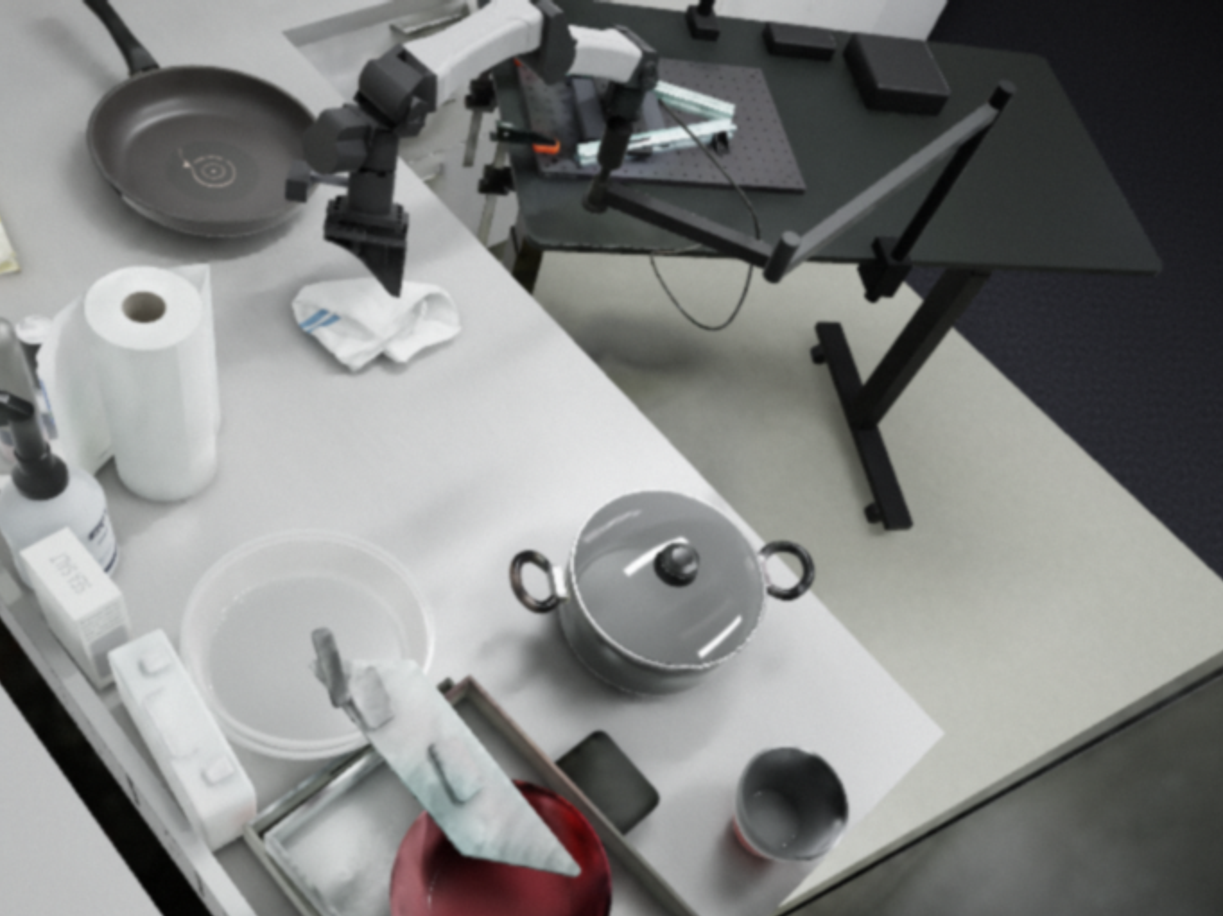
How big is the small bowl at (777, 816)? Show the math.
Actual span: about 13.2 cm
Opposite edges: (790, 744), (790, 862)
Span in pixels = 862 - 744 = 118 px
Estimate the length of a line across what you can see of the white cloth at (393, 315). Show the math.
Actual span: about 20.1 cm
Opposite edges: (308, 331), (455, 305)
Span in pixels = sqrt((455 - 308)^2 + (331 - 305)^2) = 149 px
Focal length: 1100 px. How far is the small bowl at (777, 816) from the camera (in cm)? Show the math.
Distance from the camera = focal length * actual span / span in pixels = 1100 * 13.2 / 118 = 123.1 cm
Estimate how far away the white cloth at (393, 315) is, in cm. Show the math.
Distance from the camera = focal length * actual span / span in pixels = 1100 * 20.1 / 149 = 148.4 cm
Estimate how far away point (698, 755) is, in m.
1.32
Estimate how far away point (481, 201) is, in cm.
259.1
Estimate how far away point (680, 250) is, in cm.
169.2
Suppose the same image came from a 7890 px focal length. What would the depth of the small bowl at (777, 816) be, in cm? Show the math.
Distance from the camera = focal length * actual span / span in pixels = 7890 * 13.2 / 118 = 882.6 cm
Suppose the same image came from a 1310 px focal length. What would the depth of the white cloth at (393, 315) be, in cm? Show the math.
Distance from the camera = focal length * actual span / span in pixels = 1310 * 20.1 / 149 = 176.7 cm
